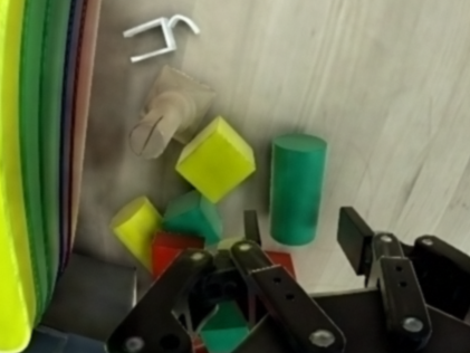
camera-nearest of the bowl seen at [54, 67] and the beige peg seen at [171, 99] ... the bowl
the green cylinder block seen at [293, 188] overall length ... 0.064 m
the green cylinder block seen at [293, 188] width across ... 0.028 m
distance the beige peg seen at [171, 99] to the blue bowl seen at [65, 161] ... 0.067 m
